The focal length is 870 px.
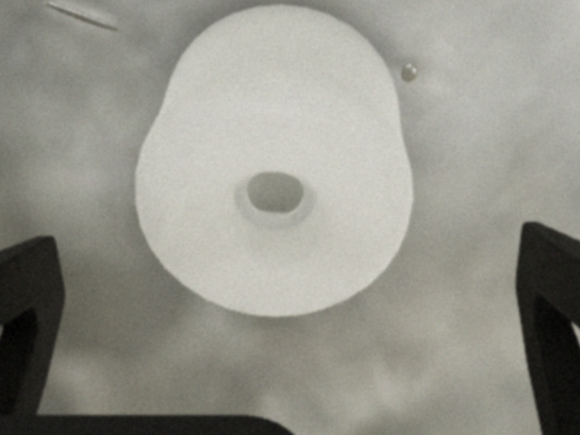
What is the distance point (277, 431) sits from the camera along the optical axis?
0.263ft

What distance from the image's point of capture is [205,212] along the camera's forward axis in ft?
0.57

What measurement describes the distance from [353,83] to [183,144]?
3.6cm

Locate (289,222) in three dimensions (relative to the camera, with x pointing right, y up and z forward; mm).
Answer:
(0, -1, 186)

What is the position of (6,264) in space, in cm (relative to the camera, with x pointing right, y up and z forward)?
(-4.4, -0.7, 13.8)

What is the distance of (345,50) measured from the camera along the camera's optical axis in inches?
7.42

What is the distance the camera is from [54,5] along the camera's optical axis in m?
0.20

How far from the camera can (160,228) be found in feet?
0.58

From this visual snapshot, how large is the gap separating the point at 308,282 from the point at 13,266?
6.3 cm

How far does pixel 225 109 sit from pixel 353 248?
3.9 cm

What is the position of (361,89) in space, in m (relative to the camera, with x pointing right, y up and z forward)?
(0.015, 0.026, 0.175)

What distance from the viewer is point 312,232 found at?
180 millimetres

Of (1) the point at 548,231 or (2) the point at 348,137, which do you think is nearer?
(1) the point at 548,231

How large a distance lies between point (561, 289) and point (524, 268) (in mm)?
24

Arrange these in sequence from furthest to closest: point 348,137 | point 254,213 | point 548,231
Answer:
point 254,213, point 348,137, point 548,231

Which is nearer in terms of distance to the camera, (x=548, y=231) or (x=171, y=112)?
(x=548, y=231)

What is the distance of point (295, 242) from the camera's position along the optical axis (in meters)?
0.18

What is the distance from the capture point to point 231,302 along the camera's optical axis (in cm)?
18.6

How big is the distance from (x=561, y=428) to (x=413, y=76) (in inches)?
3.99

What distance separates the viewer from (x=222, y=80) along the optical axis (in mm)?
166

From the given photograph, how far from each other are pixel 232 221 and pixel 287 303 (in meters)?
0.02

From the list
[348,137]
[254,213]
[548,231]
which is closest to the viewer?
[548,231]
